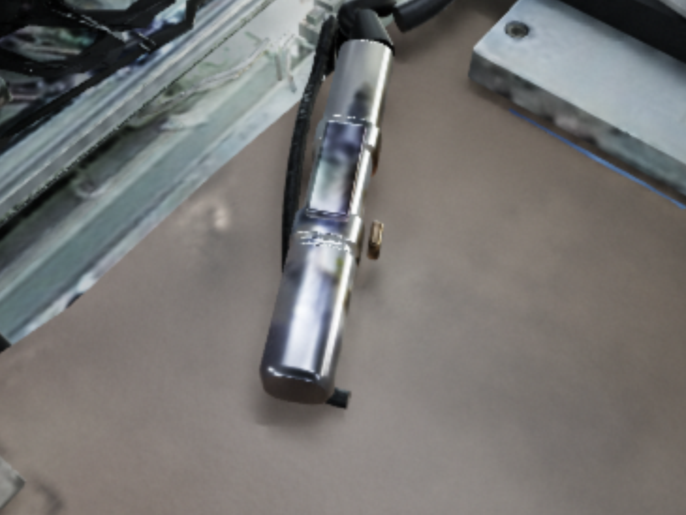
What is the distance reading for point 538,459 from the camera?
0.243m

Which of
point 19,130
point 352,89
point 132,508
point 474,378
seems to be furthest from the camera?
point 19,130

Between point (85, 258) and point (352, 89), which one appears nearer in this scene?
point (352, 89)

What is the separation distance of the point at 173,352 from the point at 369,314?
0.210ft

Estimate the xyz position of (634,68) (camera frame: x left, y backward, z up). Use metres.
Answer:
(-0.109, -0.305, 0.071)

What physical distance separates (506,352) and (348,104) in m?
0.100

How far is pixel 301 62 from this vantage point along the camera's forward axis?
57.50 inches

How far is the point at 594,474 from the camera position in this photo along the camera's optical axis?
9.50 inches

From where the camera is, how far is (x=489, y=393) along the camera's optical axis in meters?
0.254

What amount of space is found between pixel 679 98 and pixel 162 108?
1.172 meters

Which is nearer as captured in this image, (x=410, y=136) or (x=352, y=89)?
(x=352, y=89)

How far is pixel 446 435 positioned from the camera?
24.7cm

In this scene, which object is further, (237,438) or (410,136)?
(410,136)

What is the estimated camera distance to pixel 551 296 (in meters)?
0.272

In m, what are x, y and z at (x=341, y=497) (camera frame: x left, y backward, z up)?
(0.001, -0.237, -0.069)

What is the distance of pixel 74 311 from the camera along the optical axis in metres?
0.267

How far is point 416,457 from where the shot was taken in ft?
0.798

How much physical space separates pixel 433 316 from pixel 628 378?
0.064 meters

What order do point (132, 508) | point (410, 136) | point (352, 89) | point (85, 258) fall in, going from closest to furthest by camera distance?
point (132, 508) < point (352, 89) < point (410, 136) < point (85, 258)

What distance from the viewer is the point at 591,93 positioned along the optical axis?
0.299 meters

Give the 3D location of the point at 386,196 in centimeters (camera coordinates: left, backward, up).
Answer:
(-1.6, -29.3, 2.2)

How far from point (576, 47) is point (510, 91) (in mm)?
30

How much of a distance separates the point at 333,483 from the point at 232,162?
0.124 meters
